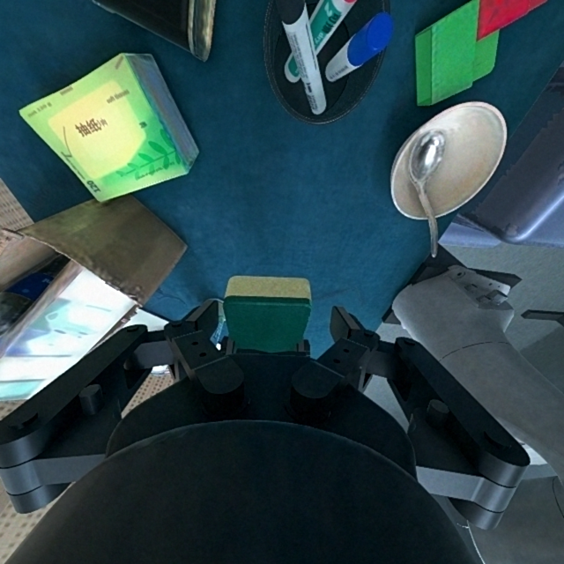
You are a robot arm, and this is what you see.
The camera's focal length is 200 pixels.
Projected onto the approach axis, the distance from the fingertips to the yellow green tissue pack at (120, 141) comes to 10.4 centimetres.
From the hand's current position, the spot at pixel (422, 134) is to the right.
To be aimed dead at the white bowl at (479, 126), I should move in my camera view up.
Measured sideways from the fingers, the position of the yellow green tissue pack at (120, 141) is 16.9 centimetres left.
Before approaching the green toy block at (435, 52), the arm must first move 15.1 centimetres right and 22.3 centimetres up.
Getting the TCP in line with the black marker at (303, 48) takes 2.2 centimetres right and 19.7 centimetres up.
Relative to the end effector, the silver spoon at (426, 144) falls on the right.
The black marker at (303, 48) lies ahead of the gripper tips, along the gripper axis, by 5.2 centimetres.
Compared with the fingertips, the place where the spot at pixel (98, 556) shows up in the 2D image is lower.
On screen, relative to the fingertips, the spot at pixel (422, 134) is higher.
